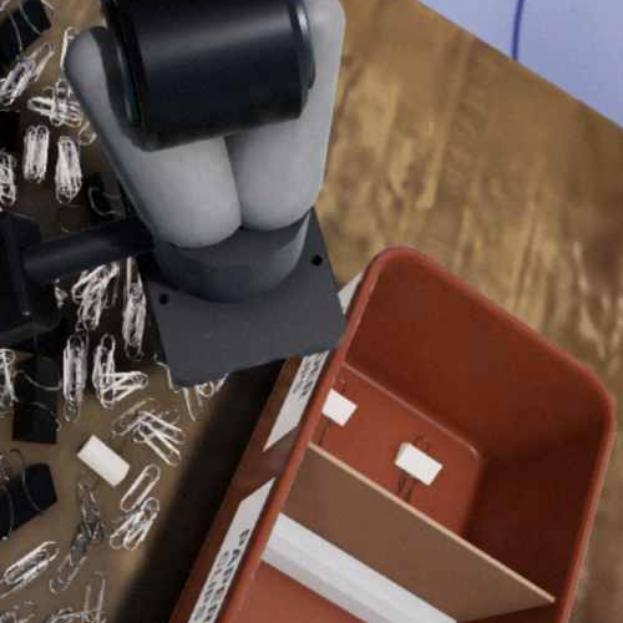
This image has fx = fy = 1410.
[request] What's the camera's distance to the black binder clip at pixel (14, 492)? Reply in plain English.
[reply] The range from the camera to the black binder clip at pixel (14, 492) is 21.9 in.
[request] How far is point (391, 297) from me, looking through this camera? Reply in plain English.
[reply] Point (391, 297) appears at a camera distance of 24.5 in.
[request] Pick the nearer of point (360, 435) and point (223, 6). Reply in plain English.
[reply] Point (360, 435) and point (223, 6) differ in depth, and the closer of them is point (223, 6).
[request] depth from camera for point (95, 466)
Reply in plain English.
[reply] The distance between the camera and point (95, 466) comes out to 23.0 in.
